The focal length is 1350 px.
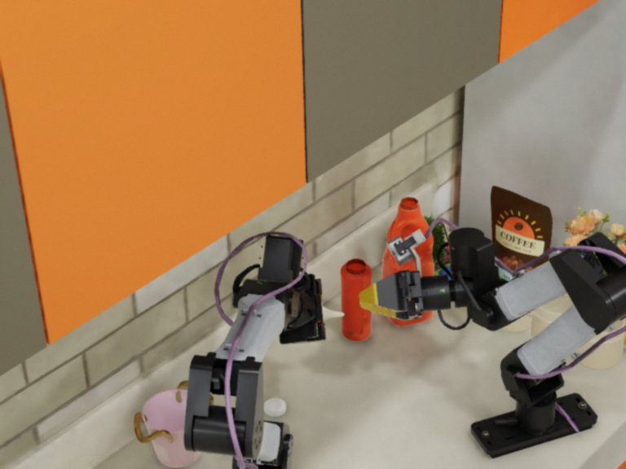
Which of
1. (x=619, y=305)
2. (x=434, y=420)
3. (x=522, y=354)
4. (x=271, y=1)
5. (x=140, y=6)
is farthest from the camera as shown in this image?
(x=434, y=420)

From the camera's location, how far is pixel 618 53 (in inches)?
89.92

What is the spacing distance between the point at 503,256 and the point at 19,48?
130.9 centimetres

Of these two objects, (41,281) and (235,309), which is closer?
(41,281)

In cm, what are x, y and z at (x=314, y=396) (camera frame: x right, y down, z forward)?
(0.2, 27.1, 227.0)

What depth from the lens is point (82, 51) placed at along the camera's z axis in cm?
126.8

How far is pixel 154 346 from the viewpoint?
2174 millimetres

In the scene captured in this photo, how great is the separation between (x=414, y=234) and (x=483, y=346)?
30.9 cm

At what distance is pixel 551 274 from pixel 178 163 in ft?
2.399

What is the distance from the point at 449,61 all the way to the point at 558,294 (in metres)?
0.415

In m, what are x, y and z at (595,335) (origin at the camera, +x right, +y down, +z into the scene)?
(0.407, 0.145, 1.952)

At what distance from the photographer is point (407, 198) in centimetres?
232.1

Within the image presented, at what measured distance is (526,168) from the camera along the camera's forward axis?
99.93 inches

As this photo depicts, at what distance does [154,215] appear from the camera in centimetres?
143.3

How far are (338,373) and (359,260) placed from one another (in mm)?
197

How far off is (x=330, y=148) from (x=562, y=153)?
937 millimetres

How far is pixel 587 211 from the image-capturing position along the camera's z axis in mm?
2487

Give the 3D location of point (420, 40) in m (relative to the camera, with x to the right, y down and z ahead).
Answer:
(0.134, -0.243, 1.695)

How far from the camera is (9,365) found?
1.350 meters

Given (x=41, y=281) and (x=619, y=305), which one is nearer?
(x=41, y=281)

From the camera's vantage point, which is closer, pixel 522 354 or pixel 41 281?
pixel 41 281

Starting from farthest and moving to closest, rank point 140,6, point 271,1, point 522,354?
point 522,354
point 271,1
point 140,6

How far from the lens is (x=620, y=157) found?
2.380 m
